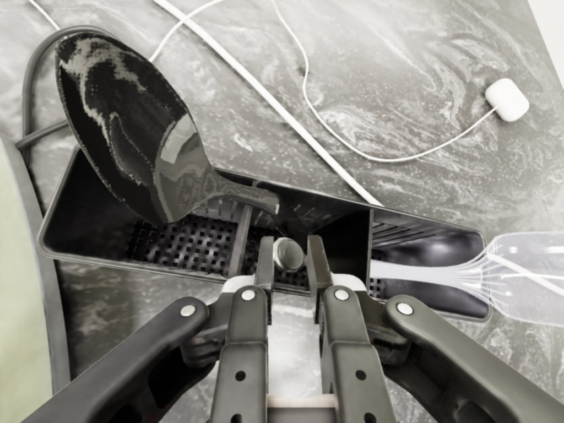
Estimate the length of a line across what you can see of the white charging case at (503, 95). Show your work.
Real size: about 5.9 cm
Endpoints: (493, 83), (520, 116)
Apparent size = sqrt((520 - 493)^2 + (116 - 83)^2) = 43 px
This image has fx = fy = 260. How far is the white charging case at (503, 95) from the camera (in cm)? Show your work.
Distance = focal length * real size / apparent size = 260 * 5.9 / 43 = 35.7 cm
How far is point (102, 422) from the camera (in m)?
0.06
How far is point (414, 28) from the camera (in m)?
0.38
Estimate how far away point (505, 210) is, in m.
0.34
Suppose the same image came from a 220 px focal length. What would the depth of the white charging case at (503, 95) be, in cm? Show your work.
Distance = focal length * real size / apparent size = 220 * 5.9 / 43 = 30.2 cm
